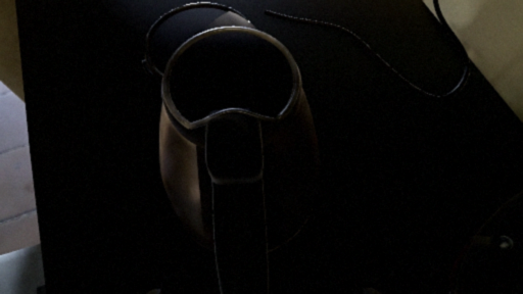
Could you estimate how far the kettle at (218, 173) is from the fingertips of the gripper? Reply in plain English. About 8.3 cm from the kettle.
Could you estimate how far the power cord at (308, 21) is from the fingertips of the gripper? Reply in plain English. About 44.9 cm from the power cord.
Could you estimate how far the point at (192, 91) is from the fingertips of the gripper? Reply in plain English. About 12.8 cm from the point at (192, 91).
